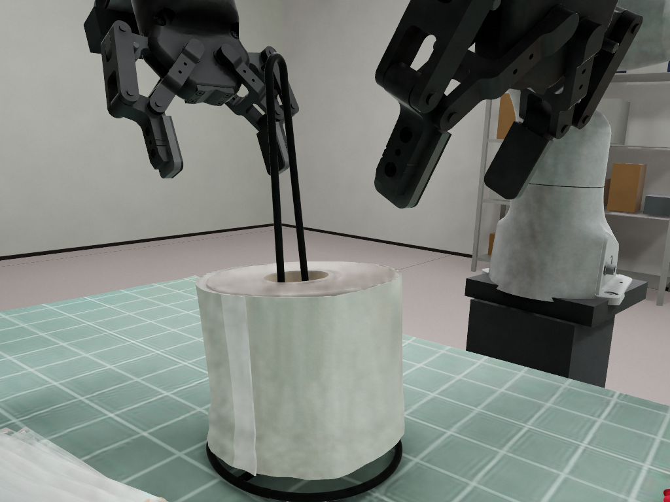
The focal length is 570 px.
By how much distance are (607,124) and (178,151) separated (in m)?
0.538

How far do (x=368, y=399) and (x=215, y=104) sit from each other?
251 mm

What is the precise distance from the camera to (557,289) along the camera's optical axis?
697mm

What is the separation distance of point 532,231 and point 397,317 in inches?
16.80

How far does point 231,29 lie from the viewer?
0.445 m

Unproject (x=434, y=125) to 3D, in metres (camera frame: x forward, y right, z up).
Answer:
(0.225, 0.039, 0.049)

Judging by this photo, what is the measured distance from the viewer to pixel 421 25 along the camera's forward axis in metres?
0.202

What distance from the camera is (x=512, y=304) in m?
0.735

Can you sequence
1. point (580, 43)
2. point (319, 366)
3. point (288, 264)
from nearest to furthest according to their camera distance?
1. point (580, 43)
2. point (319, 366)
3. point (288, 264)

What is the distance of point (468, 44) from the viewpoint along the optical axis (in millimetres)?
202

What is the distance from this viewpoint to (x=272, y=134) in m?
0.327

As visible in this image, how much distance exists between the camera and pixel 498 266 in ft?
2.490

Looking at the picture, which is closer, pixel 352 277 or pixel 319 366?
pixel 319 366

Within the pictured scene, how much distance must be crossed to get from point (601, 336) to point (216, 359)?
591 millimetres

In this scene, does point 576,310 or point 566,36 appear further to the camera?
point 576,310

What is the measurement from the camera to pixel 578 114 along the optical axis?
0.297 m

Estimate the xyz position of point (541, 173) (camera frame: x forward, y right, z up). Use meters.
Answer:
(0.695, 0.251, 0.094)
